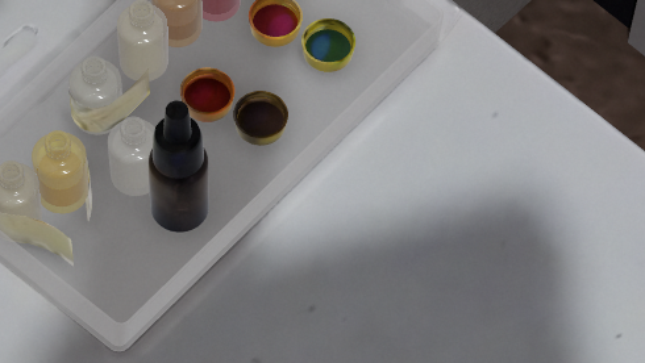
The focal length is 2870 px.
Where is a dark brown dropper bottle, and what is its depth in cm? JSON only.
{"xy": [167, 211], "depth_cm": 135.9}
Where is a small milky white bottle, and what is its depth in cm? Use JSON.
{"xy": [150, 45], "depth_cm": 138.5}
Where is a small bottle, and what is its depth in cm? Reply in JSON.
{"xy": [58, 179], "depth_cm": 134.9}
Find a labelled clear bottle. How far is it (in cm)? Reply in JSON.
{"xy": [15, 200], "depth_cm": 134.1}
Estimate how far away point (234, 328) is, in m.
1.36
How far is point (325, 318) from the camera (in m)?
1.36
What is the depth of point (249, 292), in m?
1.37
